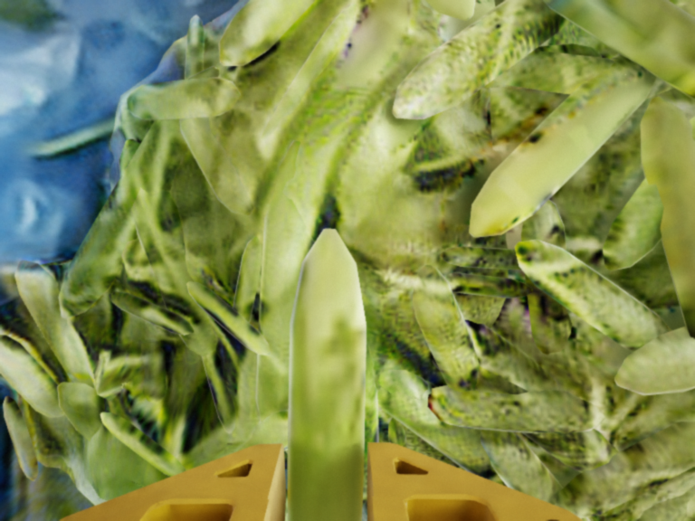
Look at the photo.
Which of these is closer to the viewer: the point at (528, 71) or the pea pod at (325, 402)? Answer: The pea pod at (325, 402).
Between the point at (129, 175) and the point at (308, 231), which is at greater depth? Answer: The point at (129, 175).
What distance is the point at (143, 121) from the camera at? Answer: 145 mm.
